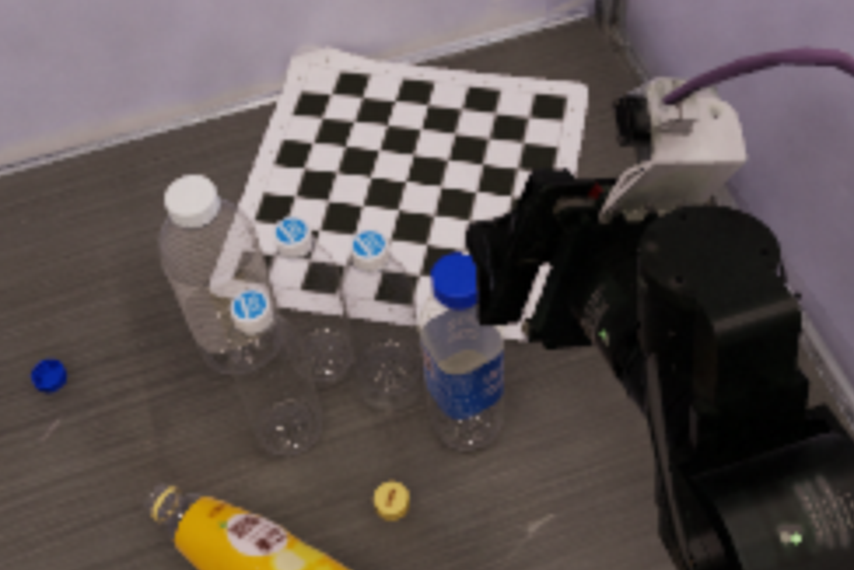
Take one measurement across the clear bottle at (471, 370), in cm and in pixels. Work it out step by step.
Physical size ~ 6.3 cm
Endpoints: (424, 370), (503, 370)
Size in pixels = 503 - 424 = 79 px
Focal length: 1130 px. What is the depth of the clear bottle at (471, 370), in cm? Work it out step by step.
Distance = focal length * physical size / size in pixels = 1130 * 6.3 / 79 = 90.1 cm
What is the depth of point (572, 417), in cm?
99.3
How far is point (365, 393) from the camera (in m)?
1.026
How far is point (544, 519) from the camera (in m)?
0.939
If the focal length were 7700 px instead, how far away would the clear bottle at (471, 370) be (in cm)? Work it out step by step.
Distance = focal length * physical size / size in pixels = 7700 * 6.3 / 79 = 614.1 cm
